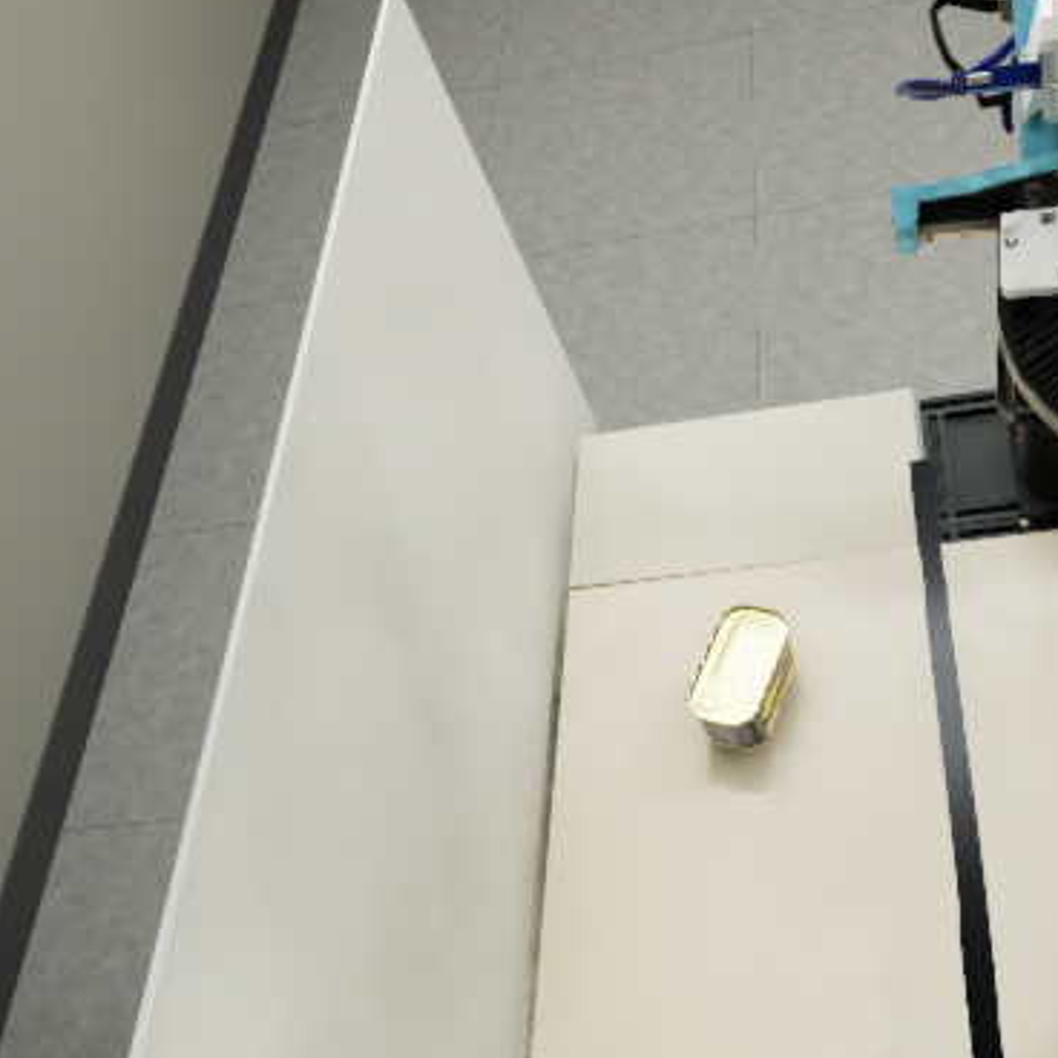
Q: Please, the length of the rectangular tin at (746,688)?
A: roughly 0.108 meters
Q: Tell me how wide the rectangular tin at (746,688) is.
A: roughly 0.071 meters
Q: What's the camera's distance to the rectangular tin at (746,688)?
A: roughly 0.949 meters
